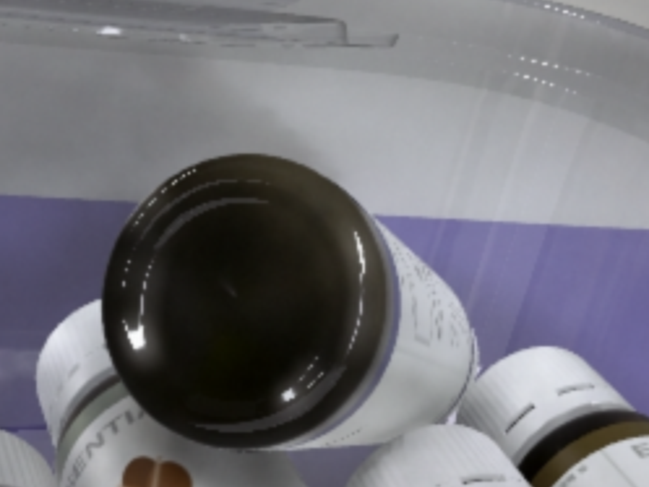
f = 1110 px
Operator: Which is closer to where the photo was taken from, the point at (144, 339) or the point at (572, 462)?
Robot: the point at (144, 339)
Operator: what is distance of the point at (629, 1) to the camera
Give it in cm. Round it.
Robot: 62 centimeters
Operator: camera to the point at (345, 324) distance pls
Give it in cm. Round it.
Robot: 8 centimeters
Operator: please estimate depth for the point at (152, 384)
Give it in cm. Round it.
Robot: 9 centimeters
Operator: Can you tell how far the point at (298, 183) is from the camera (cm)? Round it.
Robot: 9 centimeters
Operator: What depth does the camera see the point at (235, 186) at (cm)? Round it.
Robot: 9 centimeters
